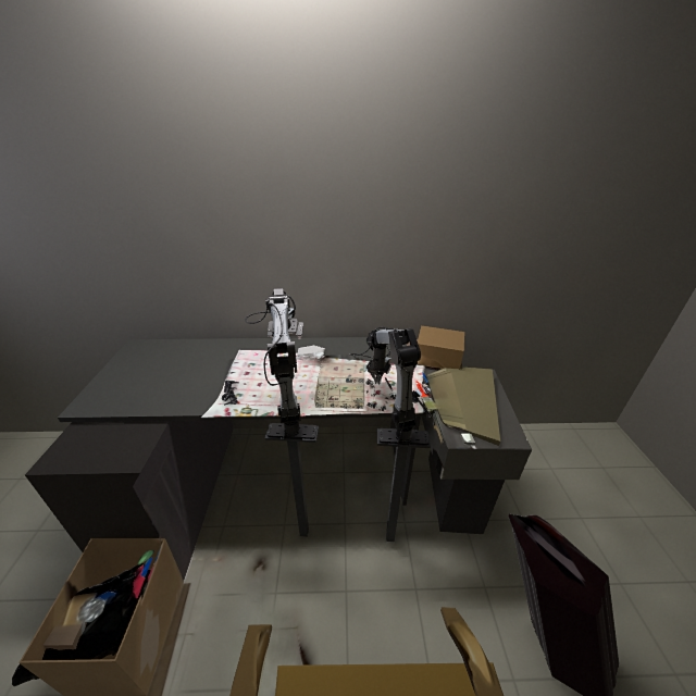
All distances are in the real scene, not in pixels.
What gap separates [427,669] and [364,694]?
200 mm

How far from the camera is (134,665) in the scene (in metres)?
1.267

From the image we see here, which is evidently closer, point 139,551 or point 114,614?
point 114,614

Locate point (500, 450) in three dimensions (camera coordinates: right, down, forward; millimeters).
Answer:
(612, 412, 1413)

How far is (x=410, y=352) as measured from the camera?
1260mm

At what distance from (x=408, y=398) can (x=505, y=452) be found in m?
0.474

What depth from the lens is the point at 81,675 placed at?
1220mm

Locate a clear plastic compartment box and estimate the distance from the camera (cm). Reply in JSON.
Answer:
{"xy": [347, 389], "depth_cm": 163.2}

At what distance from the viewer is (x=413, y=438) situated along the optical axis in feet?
4.690

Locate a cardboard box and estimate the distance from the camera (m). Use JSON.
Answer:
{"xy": [84, 643], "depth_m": 1.260}

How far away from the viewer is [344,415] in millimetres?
1574

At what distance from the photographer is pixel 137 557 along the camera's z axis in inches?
61.16

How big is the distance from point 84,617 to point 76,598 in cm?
8.9

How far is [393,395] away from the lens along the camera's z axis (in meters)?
1.656

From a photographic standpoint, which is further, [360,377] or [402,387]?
[360,377]

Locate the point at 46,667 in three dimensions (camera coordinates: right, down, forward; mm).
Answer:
(-997, 1054, 1165)

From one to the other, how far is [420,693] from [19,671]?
134.7cm

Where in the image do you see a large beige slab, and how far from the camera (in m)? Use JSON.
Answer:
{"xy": [463, 393], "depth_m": 1.650}

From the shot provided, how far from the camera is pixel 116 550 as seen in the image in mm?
1520

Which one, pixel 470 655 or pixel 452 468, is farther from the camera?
pixel 452 468
